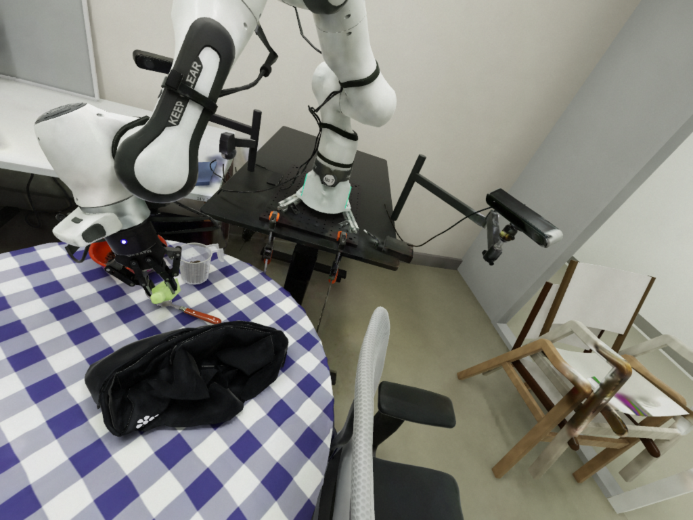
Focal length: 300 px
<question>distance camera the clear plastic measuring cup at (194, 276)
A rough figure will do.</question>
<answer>The clear plastic measuring cup at (194, 276) sits about 78 centimeters away.</answer>
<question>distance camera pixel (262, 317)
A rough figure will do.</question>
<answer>Pixel (262, 317) sits about 79 centimeters away.</answer>
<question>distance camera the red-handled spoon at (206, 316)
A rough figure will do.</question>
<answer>The red-handled spoon at (206, 316) sits about 73 centimeters away.</answer>
